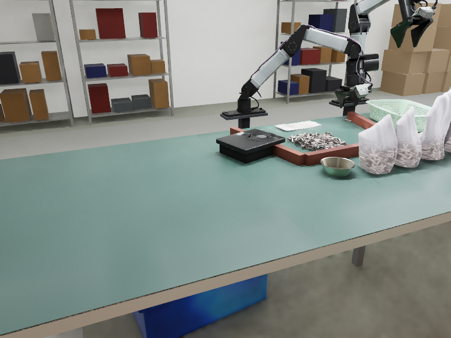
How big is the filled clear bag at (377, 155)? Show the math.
Real size: about 15.3 cm
Edge pixels: (377, 122), (378, 174)
Size in the image = sqrt((378 - 377)^2 + (174 - 122)^2) = 52 px
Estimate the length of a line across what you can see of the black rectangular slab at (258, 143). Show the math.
Real size: about 22.2 cm
Edge pixels: (221, 153), (283, 137)
Size in the image = sqrt((283 - 221)^2 + (153 - 137)^2) = 64 px
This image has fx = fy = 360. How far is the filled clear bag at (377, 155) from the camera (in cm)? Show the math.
Distance = focal length * real size / size in the image = 360 * 15.3 / 52 = 105.9 cm
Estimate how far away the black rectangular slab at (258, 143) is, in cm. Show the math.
Distance = focal length * real size / size in the image = 360 * 22.2 / 64 = 124.9 cm
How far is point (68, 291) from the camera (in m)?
0.62
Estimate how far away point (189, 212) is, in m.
0.87
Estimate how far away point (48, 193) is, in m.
0.97
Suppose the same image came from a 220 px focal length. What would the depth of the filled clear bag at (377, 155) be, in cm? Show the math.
Distance = focal length * real size / size in the image = 220 * 15.3 / 52 = 64.7 cm
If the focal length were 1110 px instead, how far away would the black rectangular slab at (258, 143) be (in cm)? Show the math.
Distance = focal length * real size / size in the image = 1110 * 22.2 / 64 = 385.0 cm
